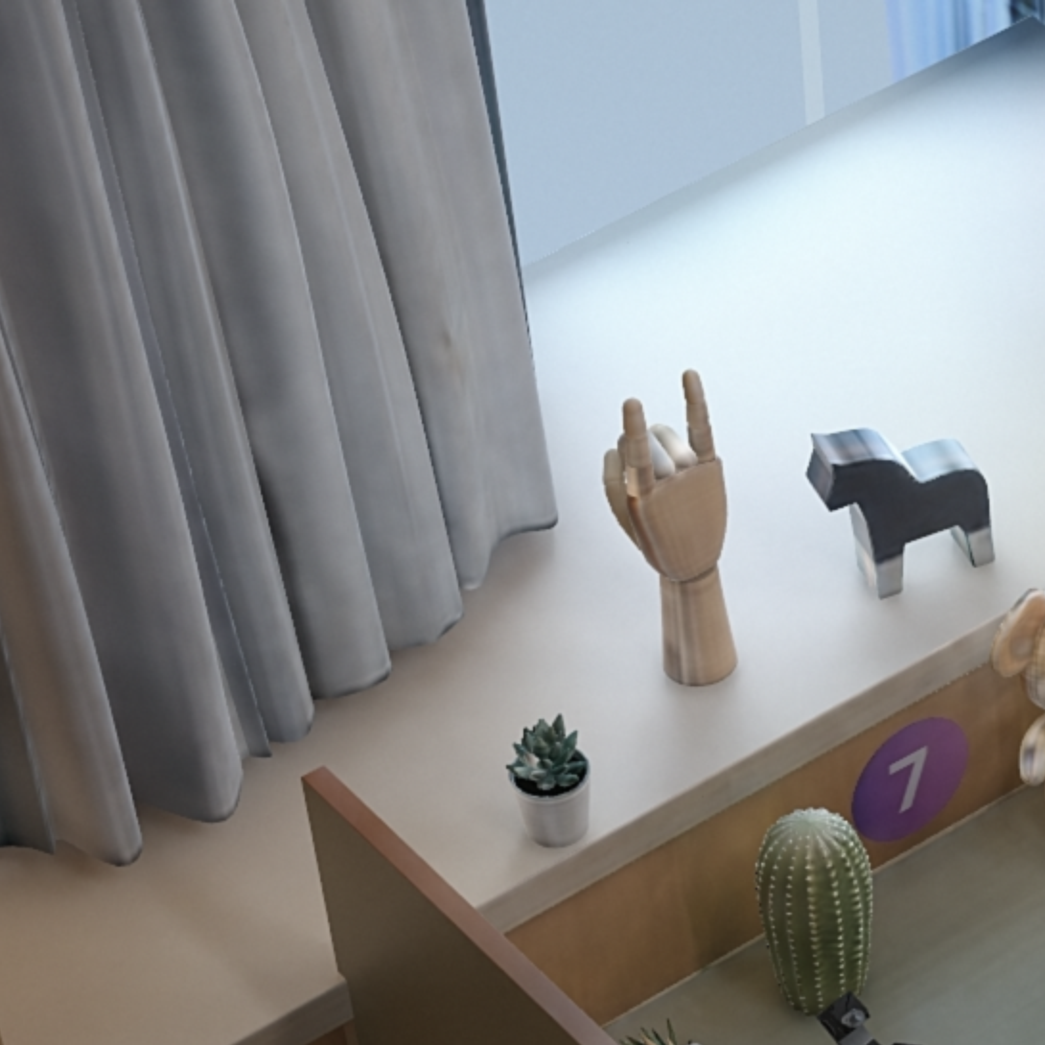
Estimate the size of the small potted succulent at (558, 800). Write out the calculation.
Real size ≈ 10.0 cm
Edge pixels: (533, 725), (573, 843)
Apparent size = √((573 - 533)² + (843 - 725)²) = 125 px
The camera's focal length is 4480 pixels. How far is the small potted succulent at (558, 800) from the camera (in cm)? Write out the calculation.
Depth = focal length · real size / apparent size = 4480 · 10.0 / 125 = 358.4 cm
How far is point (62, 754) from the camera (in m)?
3.344
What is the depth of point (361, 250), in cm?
334.1
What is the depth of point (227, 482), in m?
3.329
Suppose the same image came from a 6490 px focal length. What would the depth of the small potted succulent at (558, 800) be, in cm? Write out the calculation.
Depth = focal length · real size / apparent size = 6490 · 10.0 / 125 = 519.2 cm
